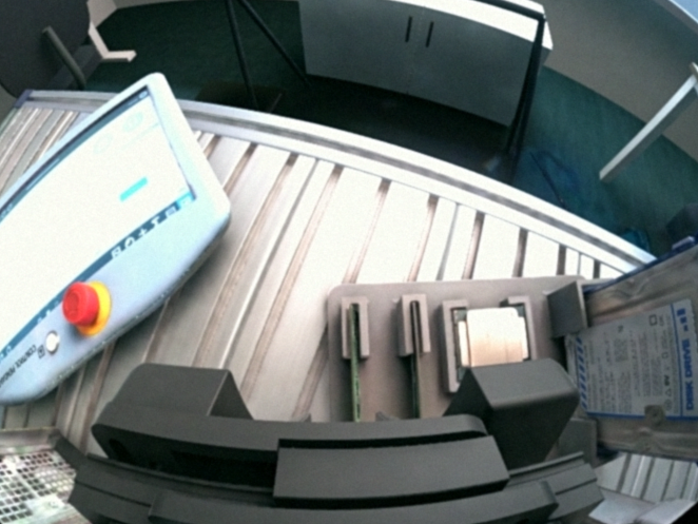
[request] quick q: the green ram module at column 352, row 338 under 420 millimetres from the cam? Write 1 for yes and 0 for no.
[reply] 1
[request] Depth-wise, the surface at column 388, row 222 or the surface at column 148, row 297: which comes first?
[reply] The surface at column 148, row 297
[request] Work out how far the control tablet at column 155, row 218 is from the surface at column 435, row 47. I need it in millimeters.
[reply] 1238 millimetres
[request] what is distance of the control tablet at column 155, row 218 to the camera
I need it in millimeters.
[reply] 208 millimetres
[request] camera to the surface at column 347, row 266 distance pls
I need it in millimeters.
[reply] 237 millimetres
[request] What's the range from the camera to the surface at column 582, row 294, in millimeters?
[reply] 182 millimetres
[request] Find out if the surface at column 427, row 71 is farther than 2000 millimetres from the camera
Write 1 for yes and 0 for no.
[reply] 0
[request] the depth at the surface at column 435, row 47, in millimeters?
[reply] 1056 millimetres
